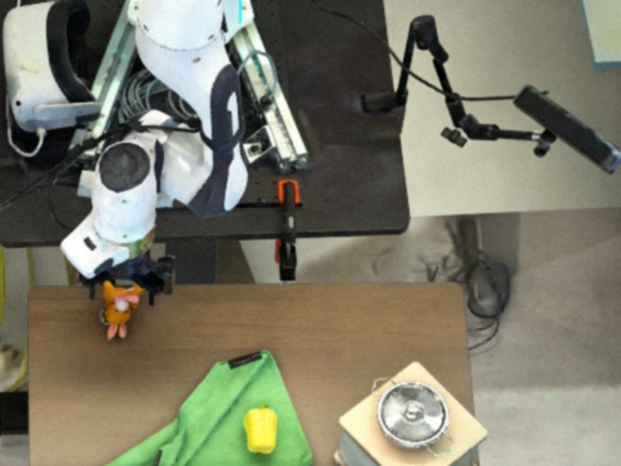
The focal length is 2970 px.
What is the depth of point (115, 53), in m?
4.390
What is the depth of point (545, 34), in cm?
543.5
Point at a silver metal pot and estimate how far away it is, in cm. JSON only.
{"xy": [417, 450], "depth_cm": 403.0}
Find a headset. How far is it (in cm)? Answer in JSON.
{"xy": [40, 73], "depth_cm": 424.2}
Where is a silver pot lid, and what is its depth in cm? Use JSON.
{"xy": [408, 422], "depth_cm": 402.6}
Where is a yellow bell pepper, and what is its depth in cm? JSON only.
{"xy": [266, 417], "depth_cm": 412.9}
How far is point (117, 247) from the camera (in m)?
4.035
